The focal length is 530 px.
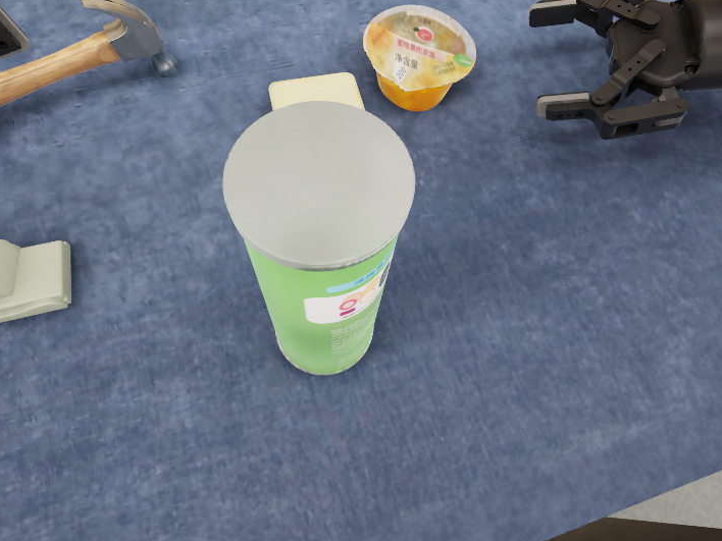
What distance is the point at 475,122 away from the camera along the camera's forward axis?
1.493 feet

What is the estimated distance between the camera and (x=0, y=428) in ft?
1.16

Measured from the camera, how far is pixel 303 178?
191mm

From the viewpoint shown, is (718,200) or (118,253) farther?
(718,200)

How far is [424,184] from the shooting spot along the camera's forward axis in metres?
0.43

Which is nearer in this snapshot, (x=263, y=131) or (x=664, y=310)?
(x=263, y=131)

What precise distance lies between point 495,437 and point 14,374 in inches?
12.44

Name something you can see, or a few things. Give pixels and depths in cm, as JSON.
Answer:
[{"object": "orange jelly cup", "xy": [411, 37], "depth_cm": 43.8}]

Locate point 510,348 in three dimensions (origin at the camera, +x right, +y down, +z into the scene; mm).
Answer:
(109, 52, 385)

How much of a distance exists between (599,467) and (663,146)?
284 mm

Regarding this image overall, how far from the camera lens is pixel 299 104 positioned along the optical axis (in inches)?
7.99

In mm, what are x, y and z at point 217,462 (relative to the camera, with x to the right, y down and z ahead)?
(-87, 114, 352)

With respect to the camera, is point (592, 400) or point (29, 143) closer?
point (592, 400)

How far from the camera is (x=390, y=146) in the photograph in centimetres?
19.8

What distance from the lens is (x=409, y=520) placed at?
0.35 meters

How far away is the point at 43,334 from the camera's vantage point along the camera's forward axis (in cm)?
37.4

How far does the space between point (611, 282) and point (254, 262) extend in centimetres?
30.4

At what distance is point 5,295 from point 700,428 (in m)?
0.48
